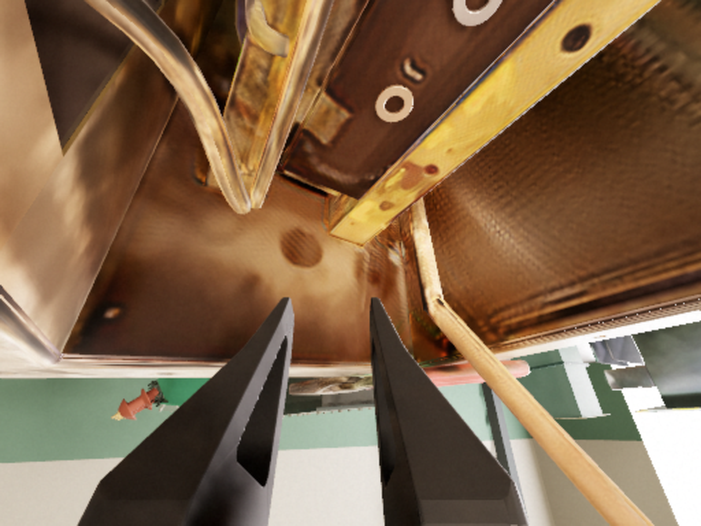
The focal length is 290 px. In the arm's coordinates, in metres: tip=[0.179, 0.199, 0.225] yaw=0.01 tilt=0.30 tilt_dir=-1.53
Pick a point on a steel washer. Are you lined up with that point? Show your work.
Steel washer: at (475, 19)
Where the gripper would land: (335, 115)
Error right in the picture ≈ 0.071 m
Error up in the picture ≈ 0.051 m
Picture right, in the arm's axes = (cos(yaw), sin(yaw)) = (cos(0.01), sin(0.01)) = (1.000, 0.010)
Picture up, in the arm's axes = (-sin(yaw), cos(yaw)) = (-0.010, 1.000)
Move = error right · picture right + error up · picture up = 0.071 · (1.000, 0.010) + 0.051 · (-0.010, 1.000) = (0.070, 0.052) m
Goal = tip + move = (0.179, 0.199) + (0.070, 0.052) = (0.249, 0.251) m
Distance to move = √(0.070² + 0.052²) = 0.087 m
Lined up (within 0.02 m)? 0.087 ≥ 0.02, so no
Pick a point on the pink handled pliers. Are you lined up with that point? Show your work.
Pink handled pliers: at (341, 381)
Where the gripper would land: (335, 115)
Error right in the picture ≈ -0.001 m
Error up in the picture ≈ -0.179 m
Picture right, in the arm's axes = (cos(yaw), sin(yaw)) = (cos(0.01), sin(0.01)) = (1.000, 0.010)
Picture up, in the arm's axes = (-sin(yaw), cos(yaw)) = (-0.010, 1.000)
Move = error right · picture right + error up · picture up = -0.001 · (1.000, 0.010) + (-0.179) · (-0.010, 1.000) = (0.001, -0.179) m
Goal = tip + move = (0.179, 0.199) + (0.001, -0.179) = (0.180, 0.020) m
Distance to move = √(0.001² + (-0.179)²) = 0.179 m
Lined up (within 0.02 m)? 0.179 ≥ 0.02, so no
